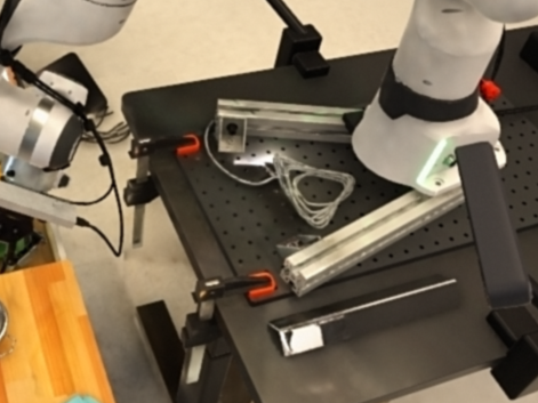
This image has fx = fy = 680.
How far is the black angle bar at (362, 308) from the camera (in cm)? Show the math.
Actual size ≈ 5.1 cm
Edge pixels: (359, 295), (370, 332)
Size in the image = √((370 − 359)² + (332 − 295)²) = 39 px
Distance = focal length × actual size ÷ size in the image = 680 × 5.1 ÷ 39 = 88.9 cm
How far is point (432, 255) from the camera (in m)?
0.95
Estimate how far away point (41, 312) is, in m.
1.01
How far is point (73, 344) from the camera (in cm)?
98.1
